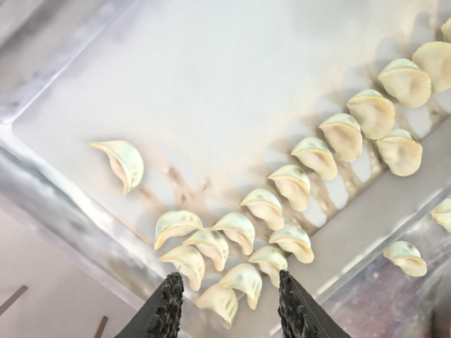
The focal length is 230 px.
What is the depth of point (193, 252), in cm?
23.5
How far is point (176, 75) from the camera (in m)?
0.214
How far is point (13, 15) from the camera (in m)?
0.153
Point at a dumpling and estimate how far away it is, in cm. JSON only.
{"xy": [119, 156], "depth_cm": 19.5}
